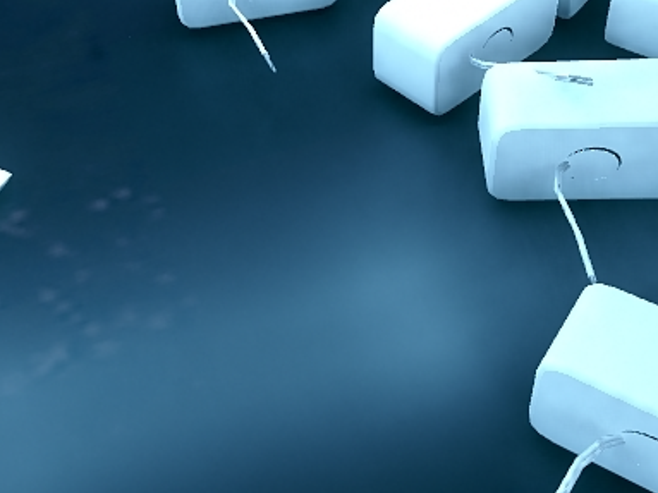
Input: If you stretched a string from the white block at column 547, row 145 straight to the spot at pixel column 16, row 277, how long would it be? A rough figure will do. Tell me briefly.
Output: About 10 centimetres apart.
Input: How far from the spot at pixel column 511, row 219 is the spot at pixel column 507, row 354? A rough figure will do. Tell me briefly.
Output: Around 3 centimetres, point to point.
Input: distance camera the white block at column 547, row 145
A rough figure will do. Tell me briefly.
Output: It's 19 centimetres away.
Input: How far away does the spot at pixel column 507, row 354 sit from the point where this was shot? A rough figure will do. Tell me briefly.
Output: The camera is 18 centimetres from the spot at pixel column 507, row 354.
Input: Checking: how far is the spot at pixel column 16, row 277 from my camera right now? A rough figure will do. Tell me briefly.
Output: Estimated at 19 centimetres.
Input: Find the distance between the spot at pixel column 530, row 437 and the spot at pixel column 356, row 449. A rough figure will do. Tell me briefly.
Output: Just about 3 centimetres.
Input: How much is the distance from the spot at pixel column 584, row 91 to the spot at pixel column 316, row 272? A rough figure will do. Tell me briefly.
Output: Best guess: 6 centimetres.
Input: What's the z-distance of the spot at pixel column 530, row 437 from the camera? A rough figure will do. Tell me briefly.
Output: Looks like 17 centimetres.
